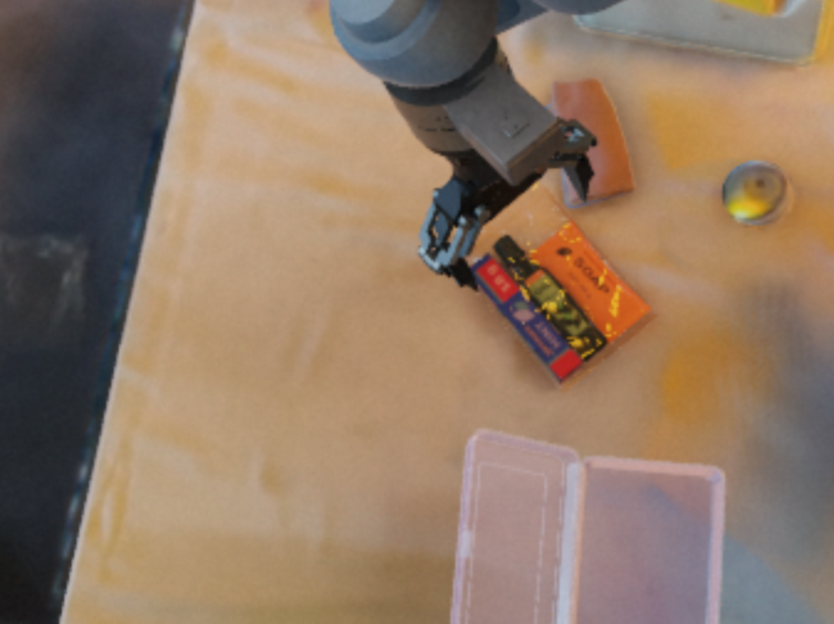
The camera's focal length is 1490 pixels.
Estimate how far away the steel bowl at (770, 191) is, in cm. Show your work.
Actual size ≈ 5.7 cm
Edge pixels: (723, 194), (796, 194)
Size in pixels = 796 − 723 = 73 px
Distance = focal length × actual size / size in pixels = 1490 × 5.7 / 73 = 116.3 cm
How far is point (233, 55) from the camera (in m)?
1.29
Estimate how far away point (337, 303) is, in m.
1.22
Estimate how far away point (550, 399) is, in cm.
117.7
